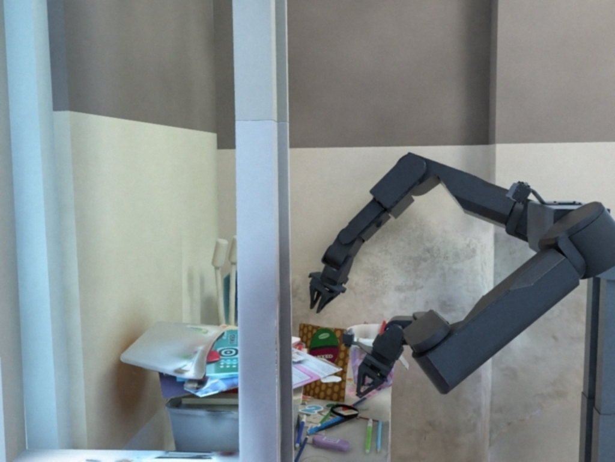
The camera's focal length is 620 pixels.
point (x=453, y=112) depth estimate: 1.83 metres
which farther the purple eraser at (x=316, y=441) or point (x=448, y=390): the purple eraser at (x=316, y=441)
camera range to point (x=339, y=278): 1.74 metres
